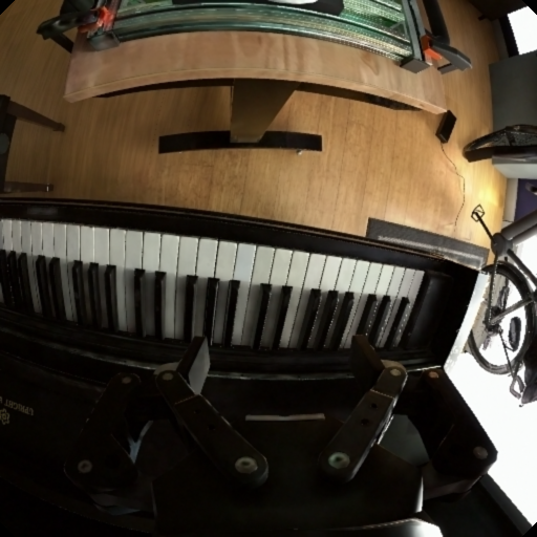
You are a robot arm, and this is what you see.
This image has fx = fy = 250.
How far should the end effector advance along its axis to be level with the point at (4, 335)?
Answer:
46 millimetres.
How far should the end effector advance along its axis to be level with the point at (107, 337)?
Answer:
121 millimetres.
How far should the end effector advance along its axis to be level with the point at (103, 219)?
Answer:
153 millimetres.
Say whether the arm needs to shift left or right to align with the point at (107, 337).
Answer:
Left.
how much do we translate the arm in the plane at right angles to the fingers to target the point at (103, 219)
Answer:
228 millimetres left and 77 millimetres up.
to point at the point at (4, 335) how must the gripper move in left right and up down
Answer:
390 millimetres left and 63 millimetres down.
